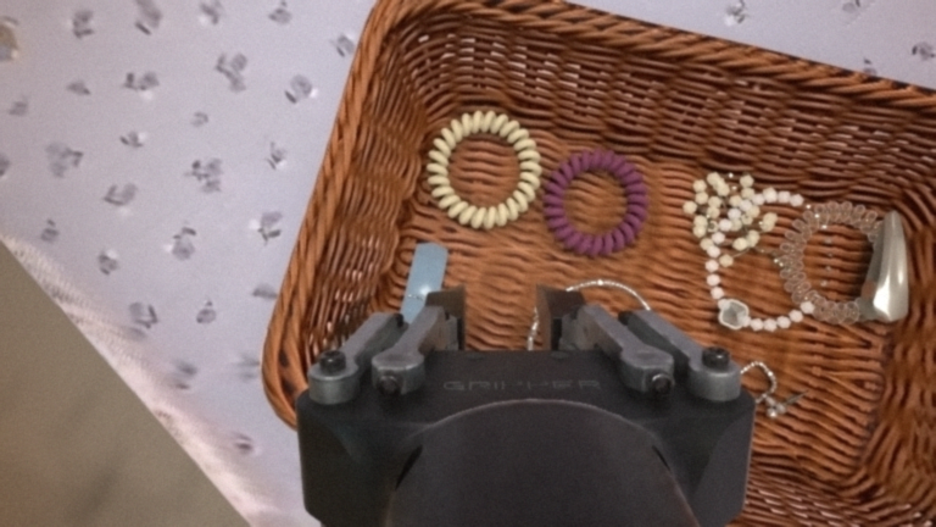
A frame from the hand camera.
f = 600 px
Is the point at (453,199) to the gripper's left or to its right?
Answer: left
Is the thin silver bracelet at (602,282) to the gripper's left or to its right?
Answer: right
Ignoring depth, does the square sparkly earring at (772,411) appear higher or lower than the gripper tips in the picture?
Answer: lower
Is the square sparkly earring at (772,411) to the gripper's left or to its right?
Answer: right
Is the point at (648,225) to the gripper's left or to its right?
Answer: right
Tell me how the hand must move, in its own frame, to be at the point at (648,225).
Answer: right by 2.9 inches, up by 0.6 inches, forward by 2.1 inches
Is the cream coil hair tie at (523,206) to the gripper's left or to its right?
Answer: right
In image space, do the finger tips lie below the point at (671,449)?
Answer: no
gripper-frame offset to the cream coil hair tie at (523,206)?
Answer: right by 0.5 inches, up by 1.0 inches, forward by 1.9 inches
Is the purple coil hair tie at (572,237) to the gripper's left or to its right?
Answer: right
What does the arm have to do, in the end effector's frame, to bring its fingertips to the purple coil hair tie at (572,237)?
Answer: right by 1.4 inches, up by 0.5 inches, forward by 1.6 inches
